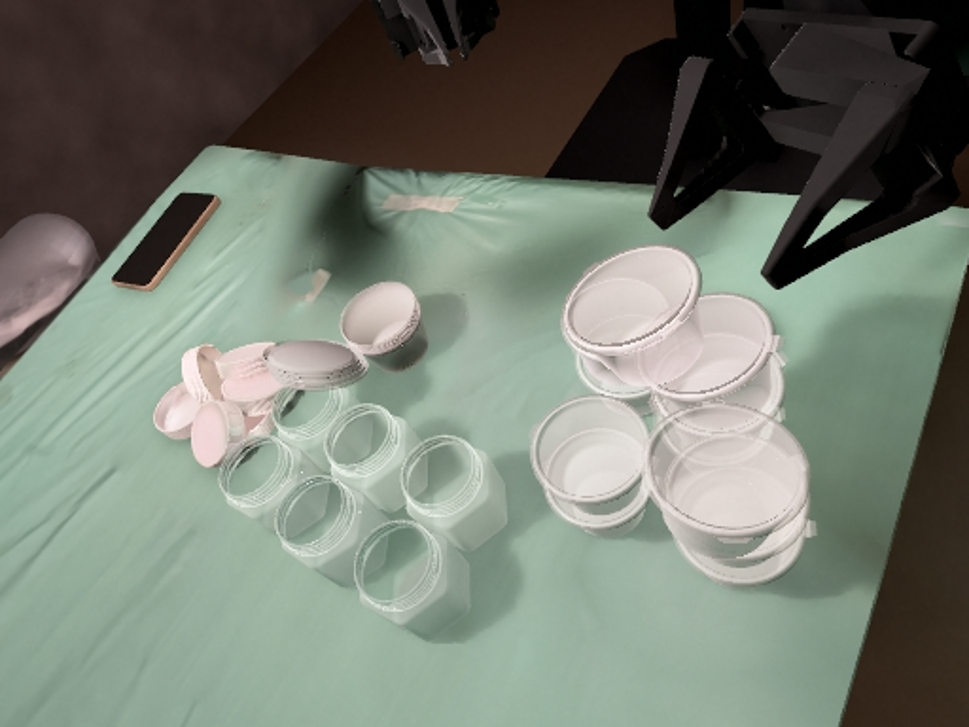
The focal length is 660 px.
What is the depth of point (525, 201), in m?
0.661
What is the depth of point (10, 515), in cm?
62.4
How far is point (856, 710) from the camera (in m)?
0.800
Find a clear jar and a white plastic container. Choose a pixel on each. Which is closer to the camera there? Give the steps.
Clear jar: at (430, 481), depth ≈ 48.0 cm
White plastic container: at (606, 305), depth ≈ 33.5 cm
Depths: 33.5 < 48.0
Answer: white plastic container
